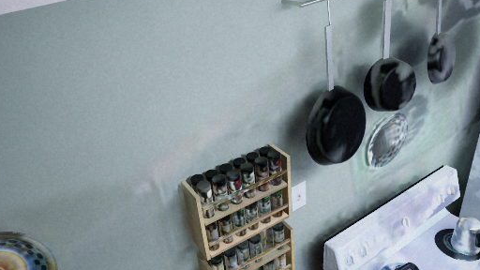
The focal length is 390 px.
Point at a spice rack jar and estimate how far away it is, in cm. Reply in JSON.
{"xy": [276, 164], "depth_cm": 117.1}
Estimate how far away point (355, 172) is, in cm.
160.9
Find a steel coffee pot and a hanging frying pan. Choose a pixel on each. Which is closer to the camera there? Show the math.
Steel coffee pot: pixel (462, 233), depth ≈ 159.2 cm
Hanging frying pan: pixel (324, 140), depth ≈ 113.8 cm
Compare the depths: 113.8 < 159.2
Closer to the camera: hanging frying pan
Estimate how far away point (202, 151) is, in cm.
113.4
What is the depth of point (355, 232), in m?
1.492
